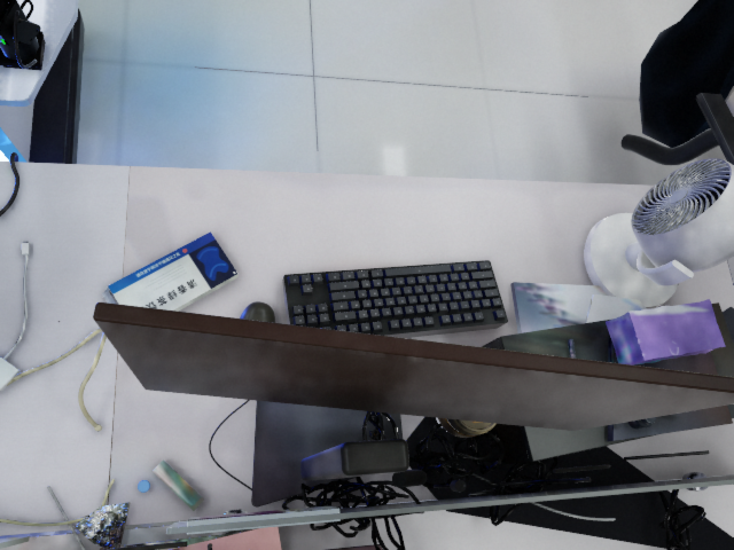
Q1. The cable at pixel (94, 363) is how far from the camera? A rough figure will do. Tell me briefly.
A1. Estimated at 90 centimetres.

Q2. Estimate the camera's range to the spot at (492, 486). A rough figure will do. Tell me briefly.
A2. That's 105 centimetres.

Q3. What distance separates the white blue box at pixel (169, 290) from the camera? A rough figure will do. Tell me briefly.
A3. The white blue box at pixel (169, 290) sits about 102 centimetres away.

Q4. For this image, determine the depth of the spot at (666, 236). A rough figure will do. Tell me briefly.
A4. The camera is 102 centimetres from the spot at (666, 236).

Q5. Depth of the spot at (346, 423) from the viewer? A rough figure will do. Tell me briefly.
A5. Roughly 103 centimetres.

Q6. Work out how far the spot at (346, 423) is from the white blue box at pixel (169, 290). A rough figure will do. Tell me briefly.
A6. I get 36 centimetres.

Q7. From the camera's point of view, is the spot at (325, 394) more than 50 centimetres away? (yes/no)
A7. yes

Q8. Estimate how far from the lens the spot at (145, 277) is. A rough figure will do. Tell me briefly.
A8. 102 centimetres, roughly.

